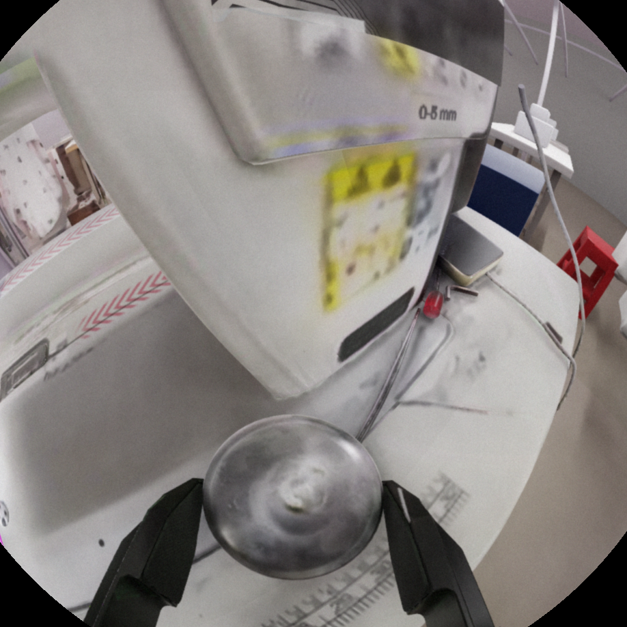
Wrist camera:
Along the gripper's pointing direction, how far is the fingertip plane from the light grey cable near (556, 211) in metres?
0.060
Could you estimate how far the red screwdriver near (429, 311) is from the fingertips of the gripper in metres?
0.134
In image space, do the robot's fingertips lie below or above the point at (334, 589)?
above
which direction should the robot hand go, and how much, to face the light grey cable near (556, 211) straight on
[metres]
right by 0.174; up by 0.125
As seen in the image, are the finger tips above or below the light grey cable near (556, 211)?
below
